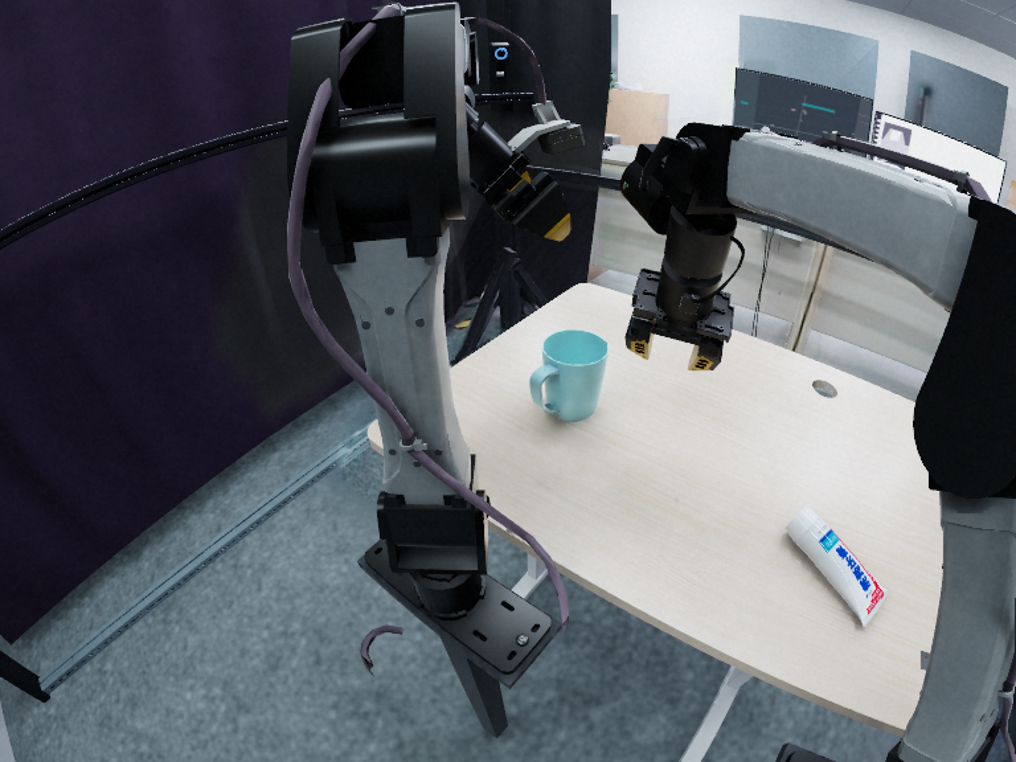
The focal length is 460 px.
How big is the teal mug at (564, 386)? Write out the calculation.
Physical span ≈ 12.6 cm
Edge pixels: (558, 418), (577, 329)
Span in the image = √((577 - 558)² + (418 - 329)²) = 91 px
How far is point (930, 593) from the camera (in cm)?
34.1
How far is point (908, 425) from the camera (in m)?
0.57
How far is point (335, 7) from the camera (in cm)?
105.4
